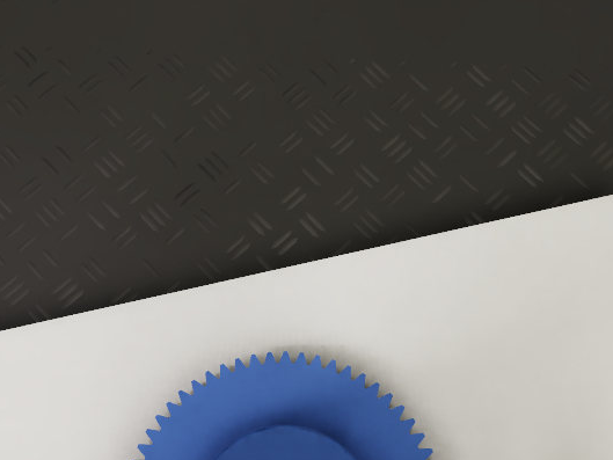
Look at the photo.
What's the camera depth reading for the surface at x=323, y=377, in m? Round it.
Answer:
0.15
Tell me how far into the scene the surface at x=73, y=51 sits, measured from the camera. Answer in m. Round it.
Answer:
0.19
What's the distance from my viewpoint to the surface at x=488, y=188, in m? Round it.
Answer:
0.18
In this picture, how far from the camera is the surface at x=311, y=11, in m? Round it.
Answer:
0.19
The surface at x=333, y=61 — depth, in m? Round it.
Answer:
0.19
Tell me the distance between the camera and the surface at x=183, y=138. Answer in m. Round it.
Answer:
0.18
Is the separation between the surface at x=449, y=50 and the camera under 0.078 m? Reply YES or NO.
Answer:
NO.
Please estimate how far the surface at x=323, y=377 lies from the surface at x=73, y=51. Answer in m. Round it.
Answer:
0.10
